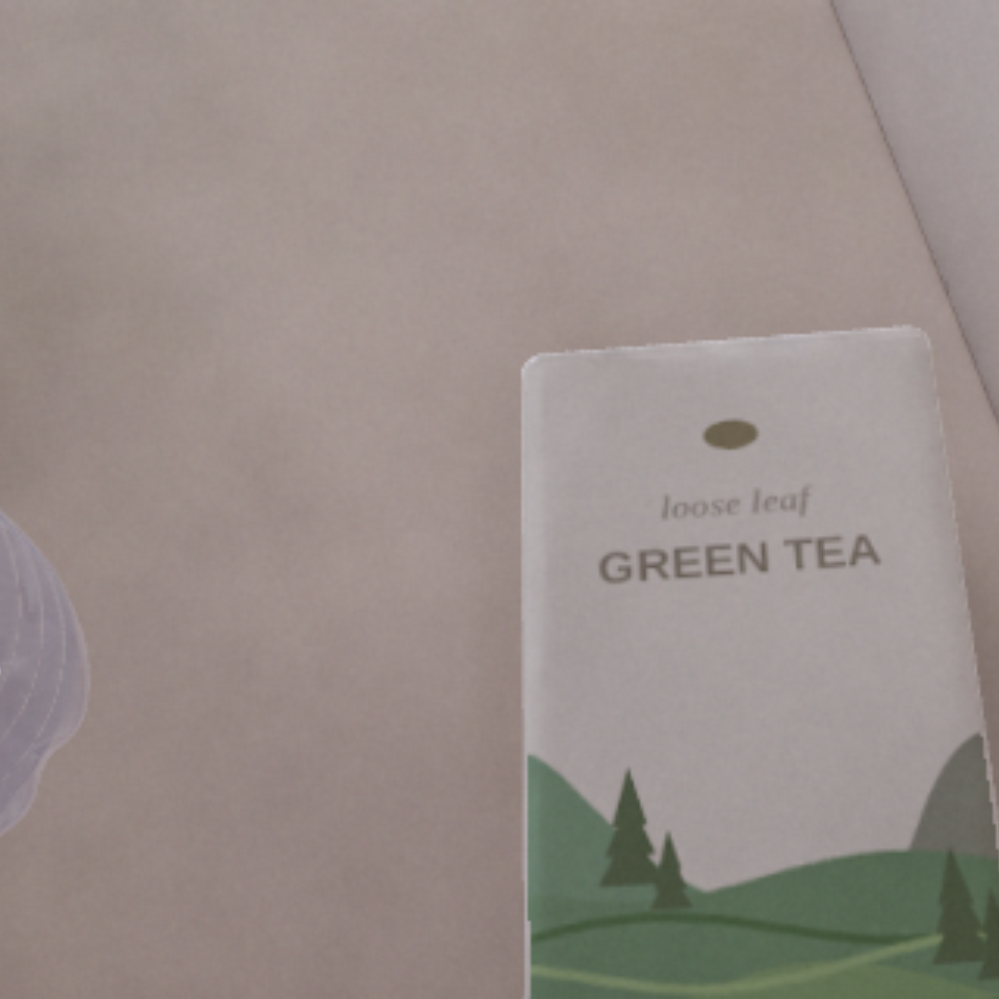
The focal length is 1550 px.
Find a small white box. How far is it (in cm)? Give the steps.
Location: (682, 685)
Opposite edges: (524, 666), (976, 663)
Size in pixels = √((976 - 524)² + (666 - 663)²) = 452 px
Real size ≈ 5.6 cm
Distance from the camera = focal length × real size / size in pixels = 1550 × 5.6 / 452 = 19.2 cm
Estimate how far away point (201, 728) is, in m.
0.271
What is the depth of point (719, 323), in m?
0.302
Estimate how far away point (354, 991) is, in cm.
24.9
